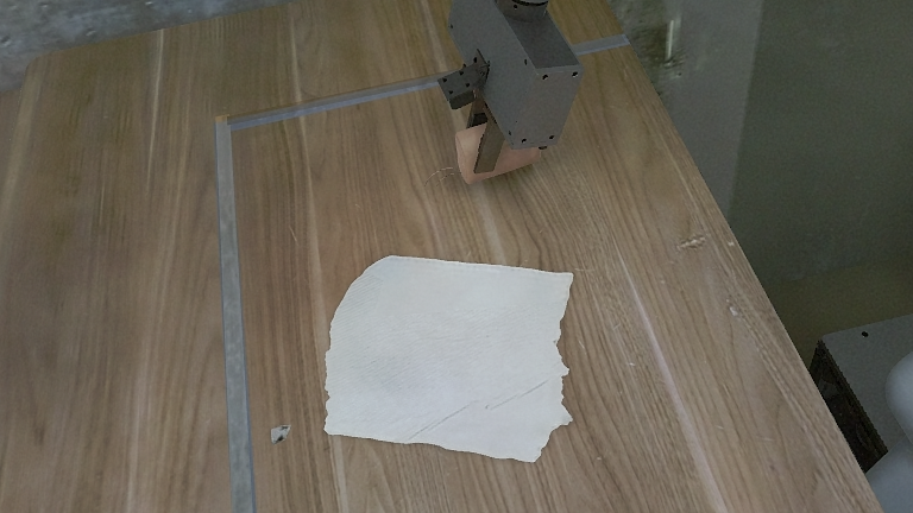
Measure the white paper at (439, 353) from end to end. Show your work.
Real size: about 21.5 cm
Edges: (330, 341), (569, 369)
Size in pixels = sqrt((569 - 330)^2 + (369 - 341)^2) = 241 px
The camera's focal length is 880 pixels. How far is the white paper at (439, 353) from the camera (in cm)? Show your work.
Depth = focal length * real size / size in pixels = 880 * 21.5 / 241 = 78.5 cm
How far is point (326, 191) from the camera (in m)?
0.928
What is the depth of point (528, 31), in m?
0.711
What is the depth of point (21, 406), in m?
0.792
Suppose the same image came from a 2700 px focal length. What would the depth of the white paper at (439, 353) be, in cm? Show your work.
Depth = focal length * real size / size in pixels = 2700 * 21.5 / 241 = 240.9 cm
